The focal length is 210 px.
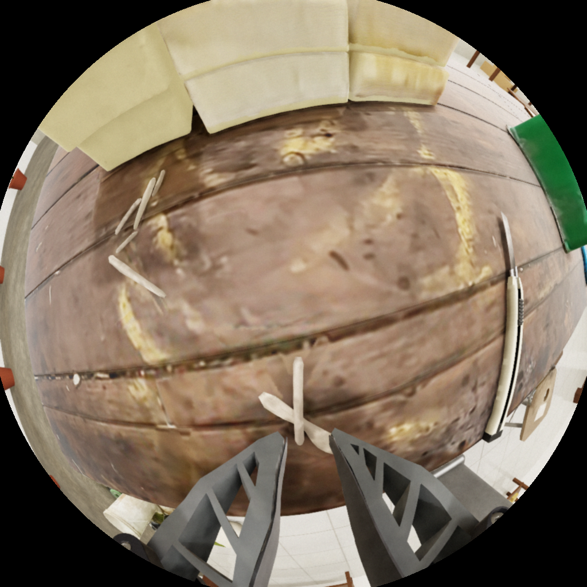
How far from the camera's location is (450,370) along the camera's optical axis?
9.9 cm

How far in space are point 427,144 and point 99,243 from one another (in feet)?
0.860

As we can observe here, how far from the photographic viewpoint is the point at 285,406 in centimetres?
9.6

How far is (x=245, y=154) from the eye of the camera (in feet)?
0.359

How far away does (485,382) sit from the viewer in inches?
3.84

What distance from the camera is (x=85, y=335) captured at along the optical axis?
9.9 centimetres

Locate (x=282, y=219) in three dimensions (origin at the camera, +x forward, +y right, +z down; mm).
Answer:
(106, -6, -39)

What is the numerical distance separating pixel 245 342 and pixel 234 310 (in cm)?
1.7

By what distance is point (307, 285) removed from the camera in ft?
0.337

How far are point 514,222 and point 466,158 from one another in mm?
75

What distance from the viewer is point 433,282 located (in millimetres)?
103

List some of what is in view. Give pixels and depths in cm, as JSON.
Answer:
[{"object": "cream utility knife", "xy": [512, 371], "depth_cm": 8.7}, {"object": "thin whitish sticks", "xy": [113, 258], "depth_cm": 10.1}]

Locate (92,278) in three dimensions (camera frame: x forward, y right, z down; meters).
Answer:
(0.103, -0.147, -0.011)

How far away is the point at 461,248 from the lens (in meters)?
0.105

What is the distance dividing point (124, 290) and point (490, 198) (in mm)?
286
